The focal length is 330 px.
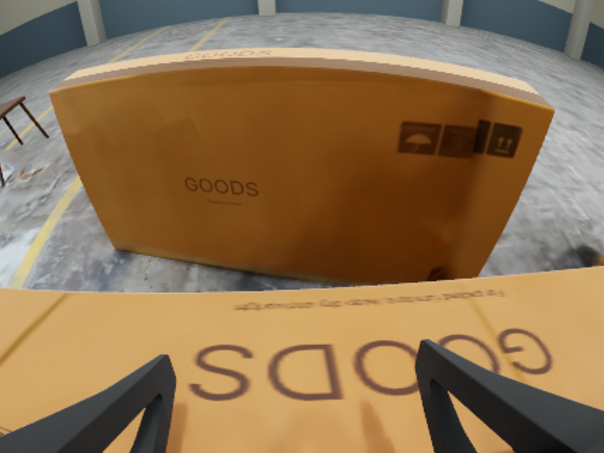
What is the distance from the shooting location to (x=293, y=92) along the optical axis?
2.273ft

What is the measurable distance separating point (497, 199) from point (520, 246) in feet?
2.245

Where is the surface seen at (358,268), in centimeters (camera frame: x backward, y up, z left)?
(-105.2, -13.3, -18.1)

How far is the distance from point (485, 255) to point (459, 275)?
0.386 feet

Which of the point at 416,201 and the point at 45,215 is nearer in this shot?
the point at 416,201

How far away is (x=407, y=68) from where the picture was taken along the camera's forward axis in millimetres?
663

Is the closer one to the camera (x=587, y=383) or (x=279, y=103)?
(x=587, y=383)

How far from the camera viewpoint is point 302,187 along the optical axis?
870mm

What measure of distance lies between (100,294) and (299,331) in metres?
0.172

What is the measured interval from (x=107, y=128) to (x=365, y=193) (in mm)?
766

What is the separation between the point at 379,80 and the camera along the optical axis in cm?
63.7

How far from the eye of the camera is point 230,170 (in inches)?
34.38

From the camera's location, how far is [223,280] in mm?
1157

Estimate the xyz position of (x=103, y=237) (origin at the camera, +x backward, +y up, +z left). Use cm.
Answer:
(-132.5, -4.1, 90.1)

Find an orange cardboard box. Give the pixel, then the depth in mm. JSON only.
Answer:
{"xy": [330, 213], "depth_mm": 913}

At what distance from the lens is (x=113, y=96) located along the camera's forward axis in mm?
766

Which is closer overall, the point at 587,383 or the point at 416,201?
the point at 587,383

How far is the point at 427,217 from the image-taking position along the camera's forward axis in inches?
33.79
